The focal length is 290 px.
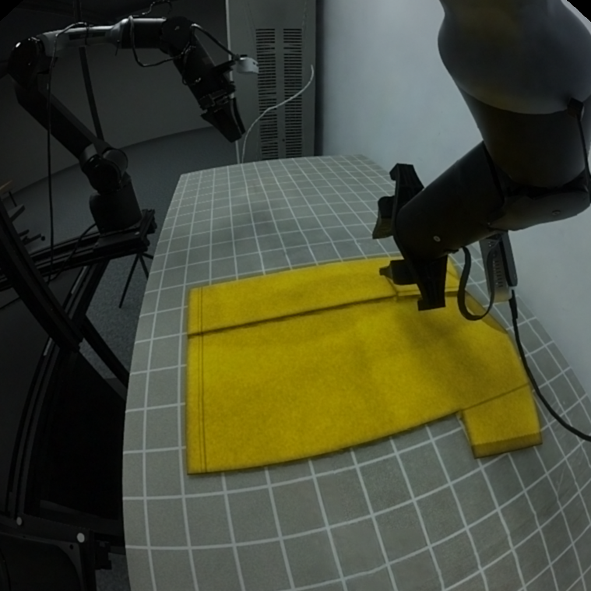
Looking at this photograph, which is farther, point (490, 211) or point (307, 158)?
point (307, 158)

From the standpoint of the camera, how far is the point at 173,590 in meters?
0.128

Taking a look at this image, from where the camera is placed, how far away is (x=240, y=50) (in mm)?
824

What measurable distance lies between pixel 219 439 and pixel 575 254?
1.555ft

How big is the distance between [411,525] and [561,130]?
272 mm

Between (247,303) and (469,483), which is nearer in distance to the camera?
(469,483)

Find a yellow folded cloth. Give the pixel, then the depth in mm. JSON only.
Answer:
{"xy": [272, 395], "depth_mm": 265}

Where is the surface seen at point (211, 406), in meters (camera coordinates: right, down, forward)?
(-0.082, 0.106, 0.257)

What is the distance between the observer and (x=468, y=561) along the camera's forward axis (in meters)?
0.136

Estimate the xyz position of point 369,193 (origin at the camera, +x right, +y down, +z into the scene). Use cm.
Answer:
(16.7, -23.4, 61.8)

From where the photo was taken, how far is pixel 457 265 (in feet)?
1.393

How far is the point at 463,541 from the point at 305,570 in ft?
0.454

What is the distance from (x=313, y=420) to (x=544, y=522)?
27.2 centimetres

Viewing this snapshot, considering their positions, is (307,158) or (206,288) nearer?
(206,288)

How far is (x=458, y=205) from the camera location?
0.524 feet

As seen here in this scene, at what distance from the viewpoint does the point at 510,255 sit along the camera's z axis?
21.8 cm

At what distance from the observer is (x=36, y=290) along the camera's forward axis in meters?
0.257

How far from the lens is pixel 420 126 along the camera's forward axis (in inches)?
20.71
